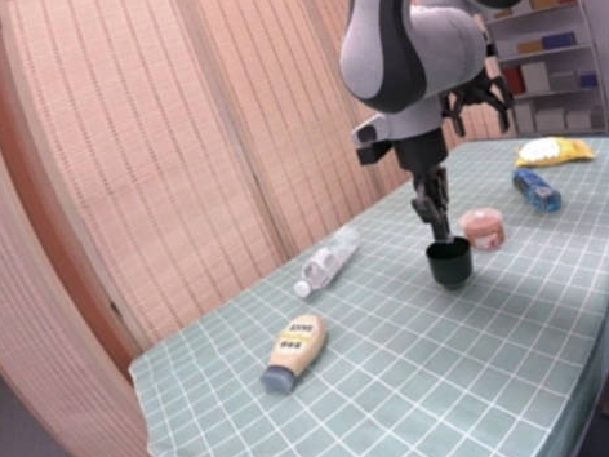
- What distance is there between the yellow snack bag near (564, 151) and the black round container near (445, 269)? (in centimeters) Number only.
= 61.0
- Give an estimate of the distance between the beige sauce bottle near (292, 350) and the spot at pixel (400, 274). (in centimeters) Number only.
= 26.6
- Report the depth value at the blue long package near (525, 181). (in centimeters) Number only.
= 68.5
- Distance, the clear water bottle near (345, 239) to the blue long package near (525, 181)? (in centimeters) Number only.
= 44.3
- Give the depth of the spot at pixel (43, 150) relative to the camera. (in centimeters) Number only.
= 58.4
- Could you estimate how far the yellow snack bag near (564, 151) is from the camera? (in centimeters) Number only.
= 75.5
